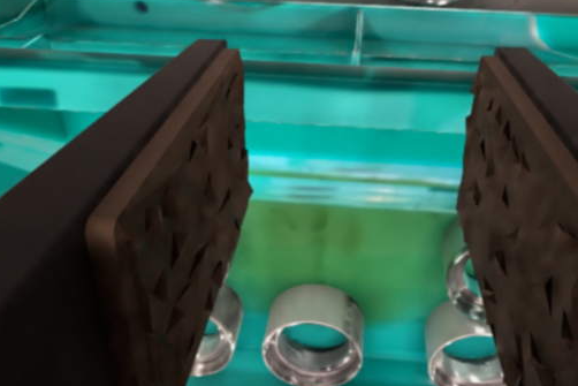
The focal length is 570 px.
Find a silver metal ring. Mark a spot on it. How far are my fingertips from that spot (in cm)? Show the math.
Where the fingertips would meet: at (355, 134), depth ≈ 8.2 cm
Silver metal ring: at (303, 364), depth ≈ 43.1 cm
Ahead = object depth − fingertip depth = 43.1 − 8.2 = 34.9 cm
Right of the fingertips ≈ -1.8 cm
Down from the fingertips ≈ 14.3 cm
Straight-line distance = √(ahead² + right² + down²) = √(34.9² + (-1.8)² + 14.3²) = 37.8 cm
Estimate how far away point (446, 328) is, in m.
0.395
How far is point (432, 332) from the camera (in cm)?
40.8
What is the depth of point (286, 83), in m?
0.194
